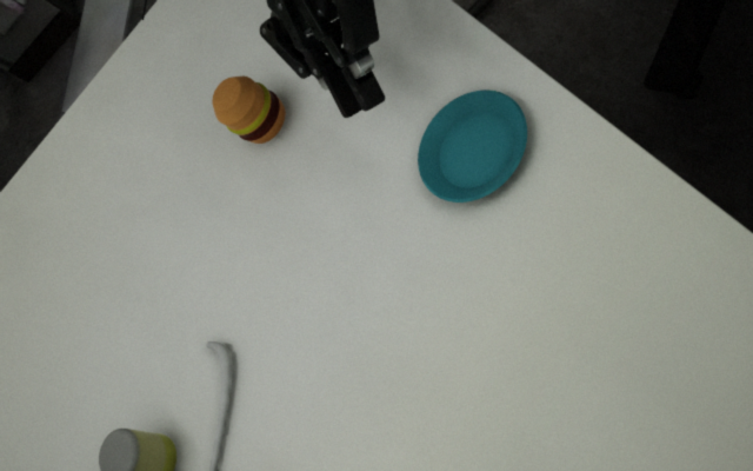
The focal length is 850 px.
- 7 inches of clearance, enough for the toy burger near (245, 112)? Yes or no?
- yes
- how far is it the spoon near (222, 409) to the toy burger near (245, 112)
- Close to 10.4 inches.
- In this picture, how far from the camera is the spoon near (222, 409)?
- The camera is 28.6 inches from the spoon near (222, 409).
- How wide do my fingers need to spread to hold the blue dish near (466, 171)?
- I'd estimate 3.8 inches.
